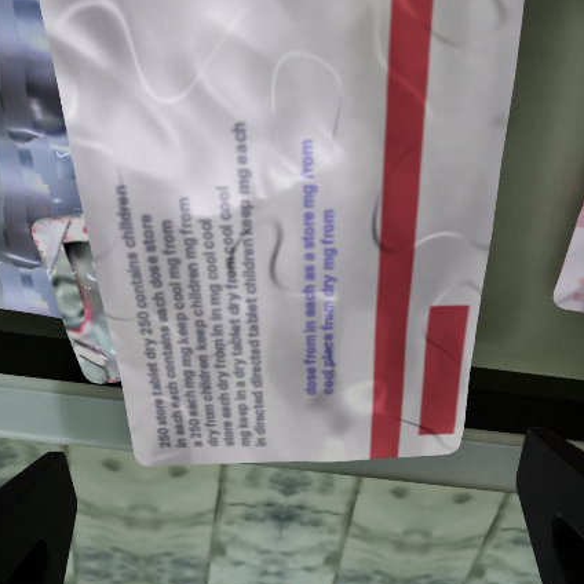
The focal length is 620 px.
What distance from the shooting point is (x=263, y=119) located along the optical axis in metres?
0.096

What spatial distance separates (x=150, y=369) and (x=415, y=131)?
0.065 m

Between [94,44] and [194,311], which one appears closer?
[94,44]

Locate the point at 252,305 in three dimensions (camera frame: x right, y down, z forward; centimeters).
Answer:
(-0.7, 0.2, 11.3)

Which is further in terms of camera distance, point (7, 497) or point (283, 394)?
point (283, 394)

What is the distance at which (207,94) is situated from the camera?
0.094 meters

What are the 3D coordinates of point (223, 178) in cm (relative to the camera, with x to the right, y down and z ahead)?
(-1.1, -1.8, 10.1)

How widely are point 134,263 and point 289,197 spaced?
0.029 meters

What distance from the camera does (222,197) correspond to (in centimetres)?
10.2

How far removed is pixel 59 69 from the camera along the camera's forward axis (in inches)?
3.61

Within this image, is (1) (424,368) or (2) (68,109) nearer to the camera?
(2) (68,109)

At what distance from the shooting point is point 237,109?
0.096m

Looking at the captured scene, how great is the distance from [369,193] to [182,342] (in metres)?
0.044

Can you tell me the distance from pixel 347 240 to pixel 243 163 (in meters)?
0.022

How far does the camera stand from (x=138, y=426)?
0.126 m

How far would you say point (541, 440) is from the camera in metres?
0.103

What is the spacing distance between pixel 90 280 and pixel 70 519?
44 mm

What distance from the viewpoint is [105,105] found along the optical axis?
0.095 metres

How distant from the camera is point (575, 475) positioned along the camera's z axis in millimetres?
92

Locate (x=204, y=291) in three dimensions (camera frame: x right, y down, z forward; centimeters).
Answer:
(-1.6, 0.0, 11.1)
